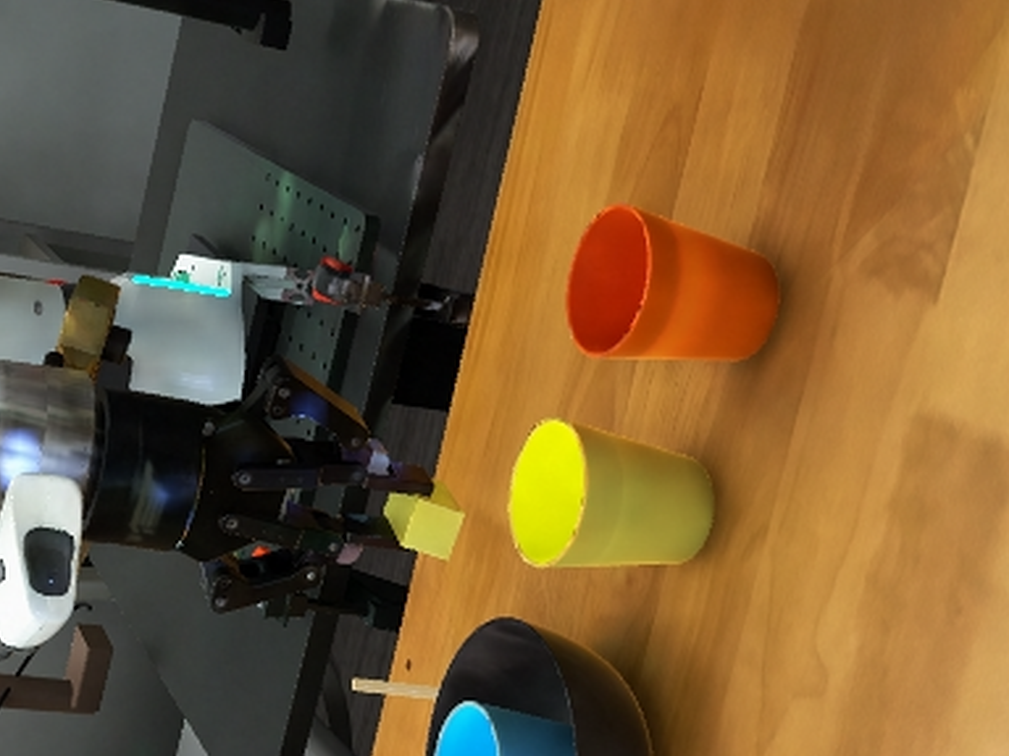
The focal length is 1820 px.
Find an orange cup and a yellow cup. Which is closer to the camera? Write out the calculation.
Orange cup: pixel (650, 290), depth: about 86.3 cm
Yellow cup: pixel (558, 502), depth: about 96.5 cm
Compare the depths: 86.3 < 96.5
Answer: orange cup
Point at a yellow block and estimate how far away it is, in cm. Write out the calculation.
Location: (421, 531)
Opposite edges: (386, 502), (459, 526)
Size in the image = sqrt((459 - 386)^2 + (526 - 502)^2) = 77 px
True size: about 4.1 cm
Depth = focal length * true size / size in the image = 1820 * 4.1 / 77 = 96.9 cm
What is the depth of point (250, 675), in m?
1.389
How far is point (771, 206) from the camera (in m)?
0.921
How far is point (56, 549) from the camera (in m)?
0.816
